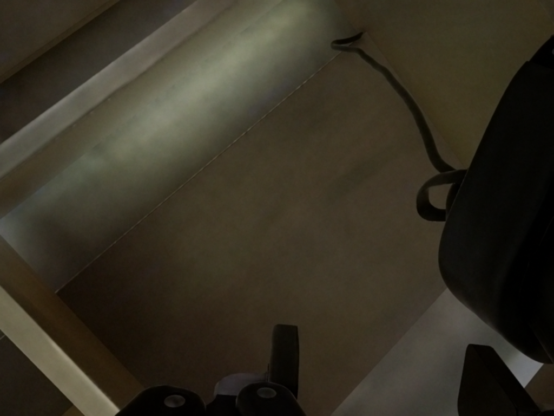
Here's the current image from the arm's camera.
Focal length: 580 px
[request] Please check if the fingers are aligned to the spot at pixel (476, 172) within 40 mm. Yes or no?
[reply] No
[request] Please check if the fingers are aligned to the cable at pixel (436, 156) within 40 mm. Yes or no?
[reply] No
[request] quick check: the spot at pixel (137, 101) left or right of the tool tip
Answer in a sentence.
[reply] Pretty sure it's left.
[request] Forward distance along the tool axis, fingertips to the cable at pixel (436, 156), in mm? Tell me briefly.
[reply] 163 mm.
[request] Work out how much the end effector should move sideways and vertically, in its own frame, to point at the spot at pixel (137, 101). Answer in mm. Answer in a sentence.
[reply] To line the gripper up with the spot at pixel (137, 101) in its own frame, it should move 159 mm to the left and 68 mm up.
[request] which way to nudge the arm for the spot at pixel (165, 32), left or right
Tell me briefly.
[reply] Going by the photo, left.
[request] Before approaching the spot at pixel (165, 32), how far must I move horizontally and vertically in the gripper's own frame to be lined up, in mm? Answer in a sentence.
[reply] You'd move 109 mm to the left and 115 mm up.
